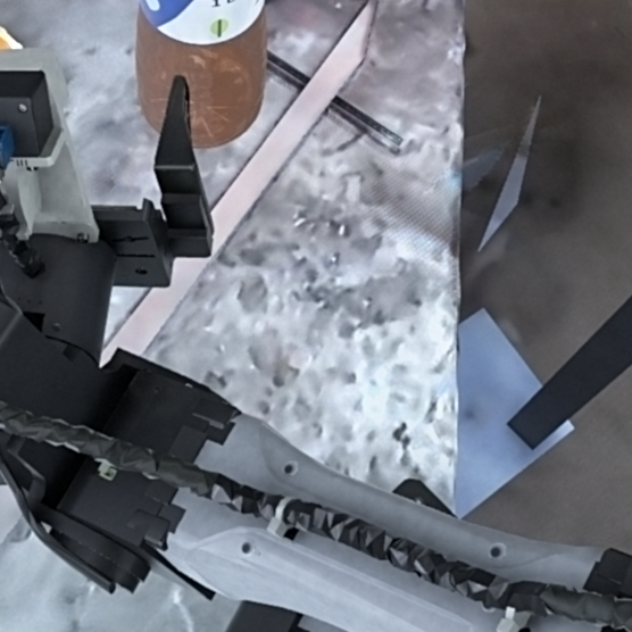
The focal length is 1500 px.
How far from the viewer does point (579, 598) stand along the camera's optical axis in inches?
18.59

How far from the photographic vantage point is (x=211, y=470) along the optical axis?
0.582 meters

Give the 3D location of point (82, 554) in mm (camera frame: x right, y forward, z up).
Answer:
(-94, 605, -95)

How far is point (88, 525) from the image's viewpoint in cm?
61.0

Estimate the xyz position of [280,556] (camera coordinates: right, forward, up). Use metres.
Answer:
(-0.013, 0.551, -0.086)

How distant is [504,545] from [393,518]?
0.043 meters

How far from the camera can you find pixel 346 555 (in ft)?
1.761

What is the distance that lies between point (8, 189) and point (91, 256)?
0.205 ft

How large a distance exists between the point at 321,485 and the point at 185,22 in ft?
1.054

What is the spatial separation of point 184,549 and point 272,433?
0.055 meters

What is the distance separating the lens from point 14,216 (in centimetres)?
63.3

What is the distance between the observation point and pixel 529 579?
1.647 ft

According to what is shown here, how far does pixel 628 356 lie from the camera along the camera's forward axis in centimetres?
143.3

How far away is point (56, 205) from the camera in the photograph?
2.162 feet

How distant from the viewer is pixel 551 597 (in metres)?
0.477

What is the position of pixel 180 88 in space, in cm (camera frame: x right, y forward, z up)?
(-6.6, 72.5, 11.1)
